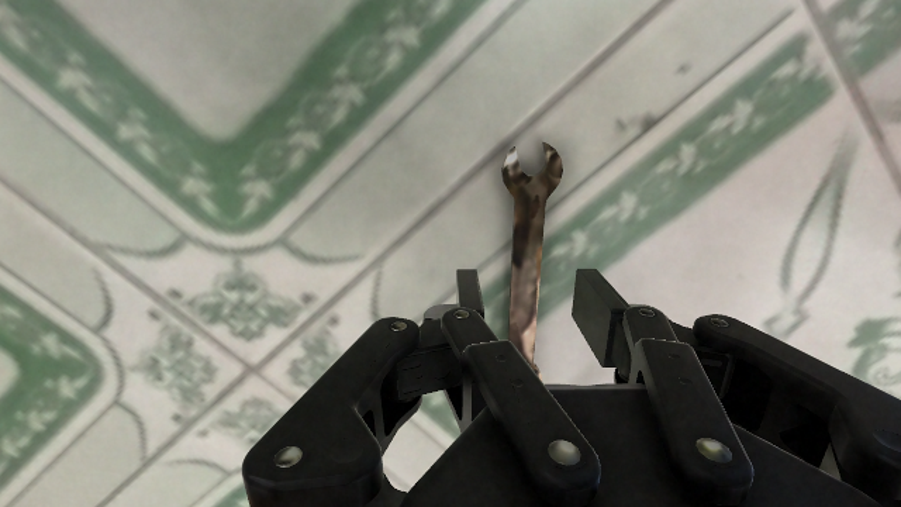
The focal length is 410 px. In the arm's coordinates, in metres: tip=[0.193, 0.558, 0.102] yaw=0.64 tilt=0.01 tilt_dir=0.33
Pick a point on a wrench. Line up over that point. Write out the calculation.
Wrench: pixel (527, 309)
Where the gripper would land: (515, 269)
Gap right in the picture ≈ 0.006 m
Gap up in the picture ≈ -0.020 m
Picture right, in the arm's axes = (cos(yaw), sin(yaw)) = (cos(0.64), sin(0.64)) = (0.802, 0.597)
Picture up, in the arm's axes = (-sin(yaw), cos(yaw)) = (-0.597, 0.802)
Move = gap right × picture right + gap up × picture up = 0.006 × (0.802, 0.597) + (-0.020) × (-0.597, 0.802) = (0.017, -0.012) m
Goal = tip + move = (0.193, 0.558) + (0.017, -0.012) = (0.210, 0.546) m
Length of the move = √(0.017² + (-0.012)²) = 0.021 m
Already lined up (within 0.02 m)? 0.021 ≥ 0.02, so no
